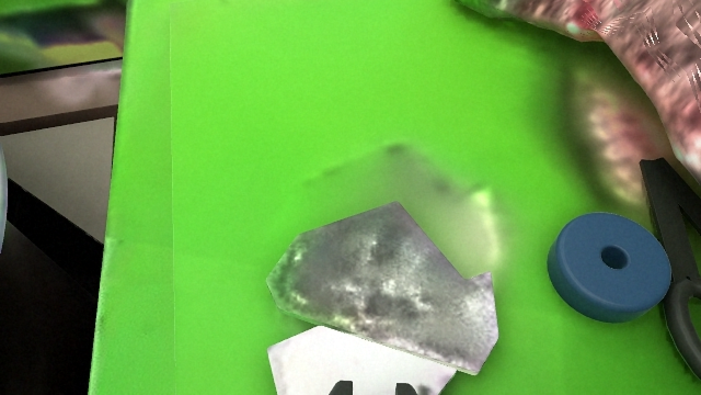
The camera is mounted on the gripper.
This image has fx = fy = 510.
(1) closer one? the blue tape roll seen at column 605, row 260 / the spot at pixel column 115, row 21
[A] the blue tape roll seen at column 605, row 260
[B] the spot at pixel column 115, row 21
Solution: A
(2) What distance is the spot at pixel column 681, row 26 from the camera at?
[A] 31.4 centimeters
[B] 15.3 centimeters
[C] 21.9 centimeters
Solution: B
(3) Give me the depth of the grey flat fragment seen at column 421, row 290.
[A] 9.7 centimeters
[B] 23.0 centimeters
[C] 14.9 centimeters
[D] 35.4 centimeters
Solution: C
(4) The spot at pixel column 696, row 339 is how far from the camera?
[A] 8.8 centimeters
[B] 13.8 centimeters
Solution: B
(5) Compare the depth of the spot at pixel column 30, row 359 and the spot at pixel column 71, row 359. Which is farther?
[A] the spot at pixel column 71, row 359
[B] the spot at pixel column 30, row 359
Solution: A
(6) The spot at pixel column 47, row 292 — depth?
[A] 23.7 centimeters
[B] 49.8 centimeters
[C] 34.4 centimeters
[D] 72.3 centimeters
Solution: A
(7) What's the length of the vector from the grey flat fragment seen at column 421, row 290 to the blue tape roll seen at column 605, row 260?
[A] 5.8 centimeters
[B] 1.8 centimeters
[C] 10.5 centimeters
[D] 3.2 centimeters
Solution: A
